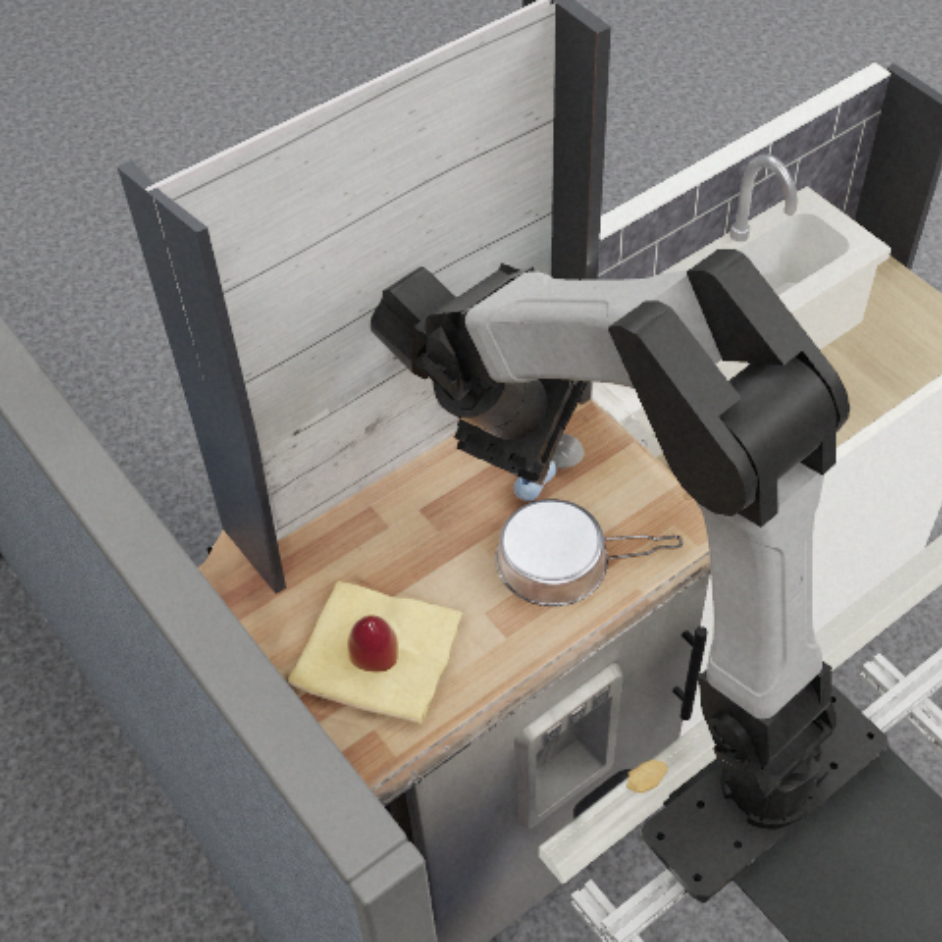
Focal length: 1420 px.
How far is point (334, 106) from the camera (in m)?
0.965
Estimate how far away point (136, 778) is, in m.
1.755
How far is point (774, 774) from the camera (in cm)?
100.0
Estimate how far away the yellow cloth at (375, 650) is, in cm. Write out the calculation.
True size ≈ 11.4 cm
Edges: (312, 631), (443, 670)
Size in pixels = √((443 - 312)² + (670 - 631)²) = 137 px
Distance = focal length × true size / size in pixels = 1420 × 11.4 / 137 = 118.2 cm
